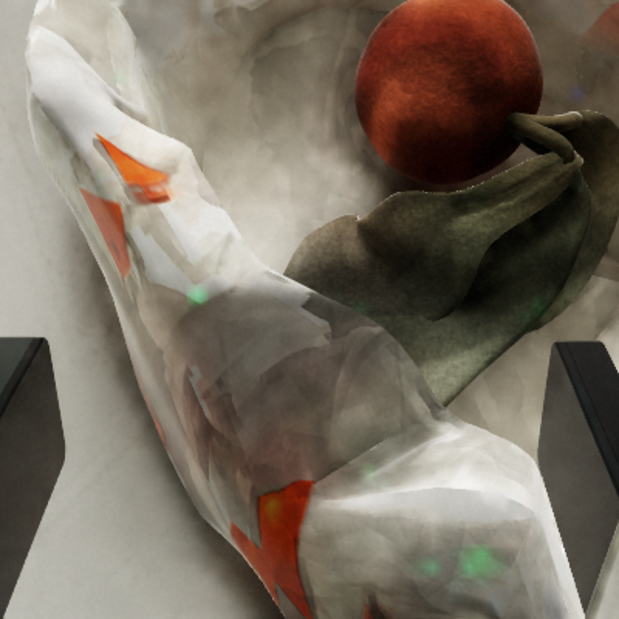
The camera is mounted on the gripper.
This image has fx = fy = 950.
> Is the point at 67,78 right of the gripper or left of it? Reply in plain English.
To line up with the point at 67,78, the gripper must shift left.
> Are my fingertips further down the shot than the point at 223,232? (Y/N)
Y.
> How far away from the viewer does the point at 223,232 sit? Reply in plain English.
The range from the camera to the point at 223,232 is 29.9cm.
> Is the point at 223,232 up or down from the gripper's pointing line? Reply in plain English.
In the gripper's own frame, pointing straight at the point at 223,232 requires the gripper to move down.
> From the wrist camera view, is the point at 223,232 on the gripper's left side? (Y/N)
Y
